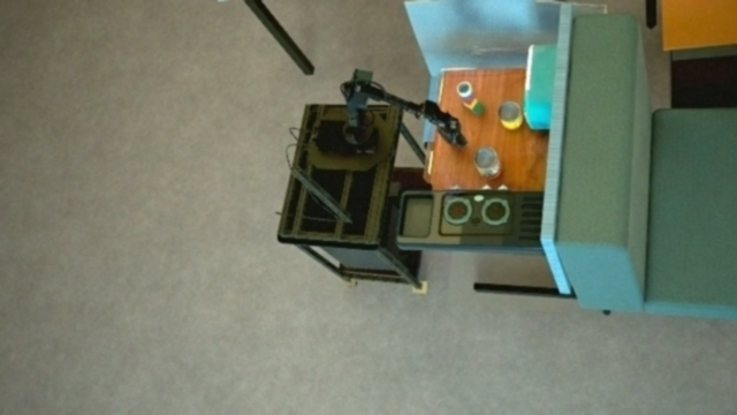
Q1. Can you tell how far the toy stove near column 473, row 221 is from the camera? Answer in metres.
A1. 2.30

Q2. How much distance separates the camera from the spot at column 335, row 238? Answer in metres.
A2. 2.47

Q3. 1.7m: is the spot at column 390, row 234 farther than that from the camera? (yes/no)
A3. yes

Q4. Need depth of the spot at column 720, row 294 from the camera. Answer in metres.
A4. 2.31

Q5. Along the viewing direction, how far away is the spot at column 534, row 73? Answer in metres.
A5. 2.27

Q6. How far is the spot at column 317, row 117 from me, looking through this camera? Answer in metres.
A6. 2.65

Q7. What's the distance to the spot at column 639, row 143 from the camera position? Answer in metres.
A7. 2.17

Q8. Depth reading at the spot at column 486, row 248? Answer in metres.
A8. 2.27

